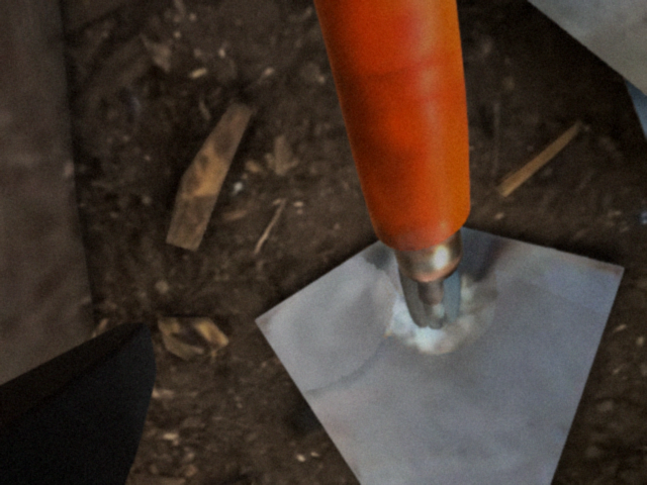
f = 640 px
Prompt: The orange handled steel trowel at column 399, row 360 and the wood splinter at column 575, row 127: which of them is farther from the lens? Reply in plain English.
Response: Given the orange handled steel trowel at column 399, row 360 and the wood splinter at column 575, row 127, the farther one from the lens is the orange handled steel trowel.

Prompt: Compute the depth of point column 135, row 411 in camera coordinates. Reply in plain English.
Response: Point column 135, row 411 is at a depth of 0.100 metres.

Prompt: Please report the distance between the lens and the short wood offcut at column 190, row 189. Reply in plain English.
Response: The camera is separated from the short wood offcut at column 190, row 189 by 0.212 metres.

Prompt: Camera-to-point column 542, row 168 range? Reply in plain English.
Response: The camera's distance to point column 542, row 168 comes out to 0.211 metres.

Prompt: quick q: the wood chip at column 207, row 338 under 0.1 metres from the cam? (yes/no)
Response: no

